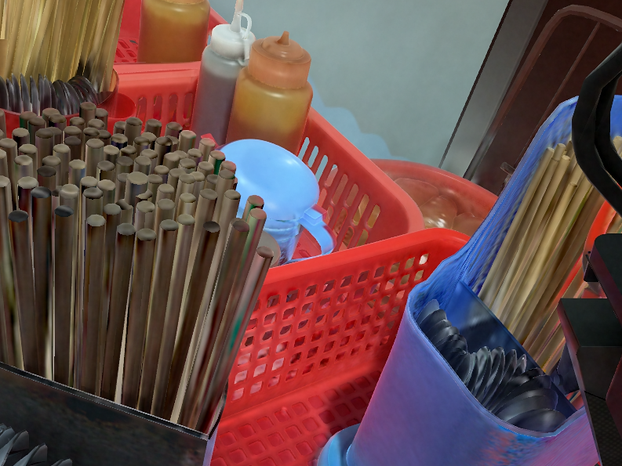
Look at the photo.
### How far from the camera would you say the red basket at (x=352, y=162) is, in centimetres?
61.7 cm

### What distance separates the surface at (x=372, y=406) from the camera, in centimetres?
42.1 cm

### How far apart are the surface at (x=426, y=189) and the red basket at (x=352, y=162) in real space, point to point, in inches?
19.0 in

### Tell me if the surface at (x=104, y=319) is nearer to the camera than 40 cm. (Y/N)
Y

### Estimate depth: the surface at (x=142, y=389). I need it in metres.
0.254 m

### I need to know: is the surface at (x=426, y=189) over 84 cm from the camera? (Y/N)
Y

